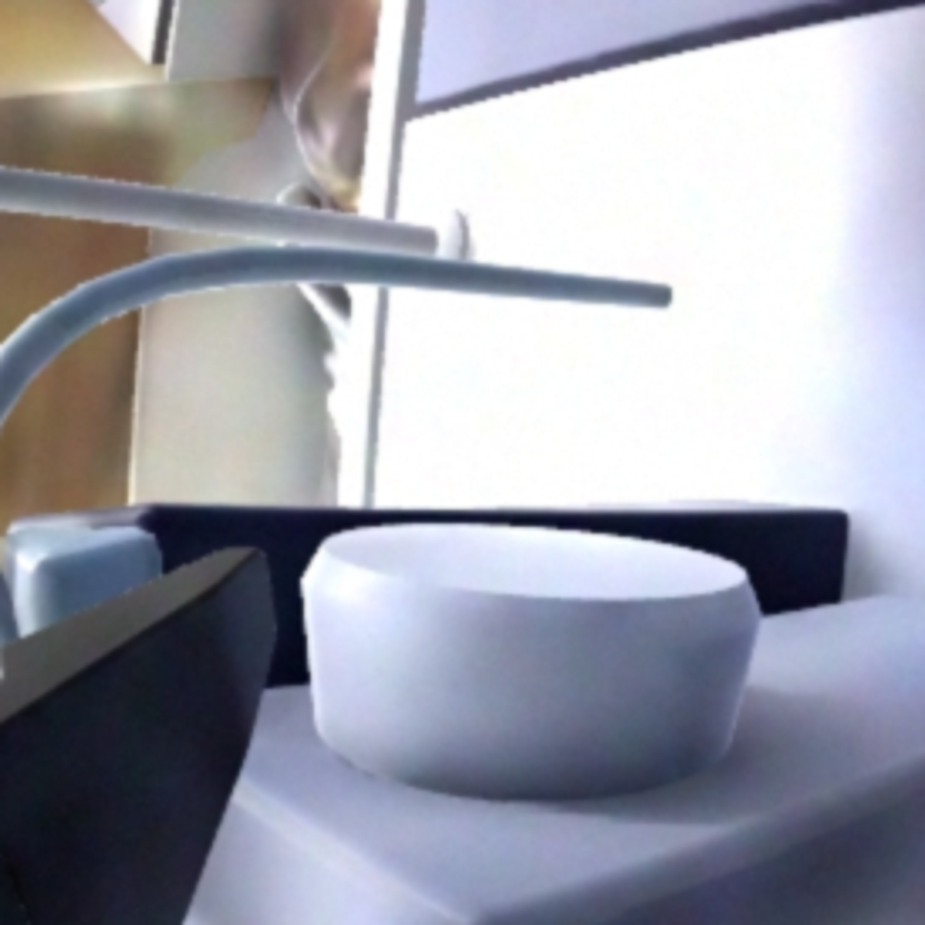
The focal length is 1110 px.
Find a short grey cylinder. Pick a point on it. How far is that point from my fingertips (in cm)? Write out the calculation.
Where the fingertips would meet: pixel (683, 595), depth ≈ 11.1 cm
Short grey cylinder: pixel (592, 632), depth ≈ 13.6 cm
Forward = object depth - fingertip depth = 13.6 - 11.1 = 2.5 cm
Right of the fingertips ≈ -0.9 cm
Down from the fingertips ≈ 0.9 cm
Straight-line distance = sqrt(forward^2 + right^2 + down^2) = sqrt(2.5^2 + (-0.9)^2 + 0.9^2) = 2.8 cm
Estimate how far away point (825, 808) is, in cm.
13.8
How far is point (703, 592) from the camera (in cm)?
14.8
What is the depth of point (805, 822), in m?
0.134
